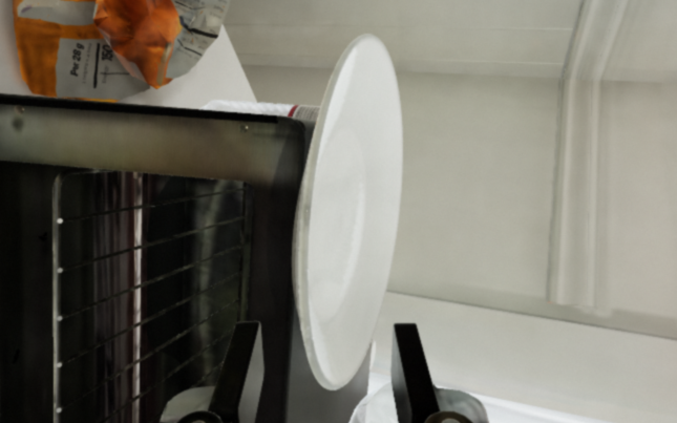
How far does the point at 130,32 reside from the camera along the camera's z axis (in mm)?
311

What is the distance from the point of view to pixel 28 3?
0.960 ft

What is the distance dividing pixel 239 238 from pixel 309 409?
21.7cm

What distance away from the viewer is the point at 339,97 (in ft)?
0.747

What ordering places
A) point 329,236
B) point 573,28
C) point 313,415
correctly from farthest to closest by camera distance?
point 573,28 → point 313,415 → point 329,236

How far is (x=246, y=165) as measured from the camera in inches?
8.89

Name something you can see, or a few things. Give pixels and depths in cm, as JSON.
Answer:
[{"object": "white plate", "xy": [367, 187], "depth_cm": 30.8}, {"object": "wire oven rack", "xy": [58, 342], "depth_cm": 25.2}]

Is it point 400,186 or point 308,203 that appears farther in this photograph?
point 400,186

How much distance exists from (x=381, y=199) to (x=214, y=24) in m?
0.164

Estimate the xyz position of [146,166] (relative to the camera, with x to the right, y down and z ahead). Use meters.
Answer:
(-0.087, -0.021, 0.233)

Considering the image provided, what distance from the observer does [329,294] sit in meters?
0.259

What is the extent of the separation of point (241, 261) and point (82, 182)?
0.151 m

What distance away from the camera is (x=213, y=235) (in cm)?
45.1

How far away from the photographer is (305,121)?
0.233m

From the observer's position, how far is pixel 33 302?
0.303 m

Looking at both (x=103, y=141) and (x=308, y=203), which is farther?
(x=103, y=141)

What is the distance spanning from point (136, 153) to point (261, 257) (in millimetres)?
74

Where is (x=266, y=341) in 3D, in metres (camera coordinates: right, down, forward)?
(-0.033, 0.060, 0.236)
